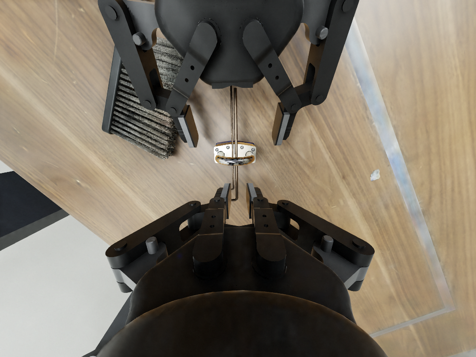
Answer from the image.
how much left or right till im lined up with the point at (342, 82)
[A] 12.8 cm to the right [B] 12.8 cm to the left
A

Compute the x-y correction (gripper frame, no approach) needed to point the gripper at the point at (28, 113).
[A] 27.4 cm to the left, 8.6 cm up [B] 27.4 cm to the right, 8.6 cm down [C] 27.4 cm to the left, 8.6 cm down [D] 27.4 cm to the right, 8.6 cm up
A

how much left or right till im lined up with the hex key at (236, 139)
0.3 cm to the left

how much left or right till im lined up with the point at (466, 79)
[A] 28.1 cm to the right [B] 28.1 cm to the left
A

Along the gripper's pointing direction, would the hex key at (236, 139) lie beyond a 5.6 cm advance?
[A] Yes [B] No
B

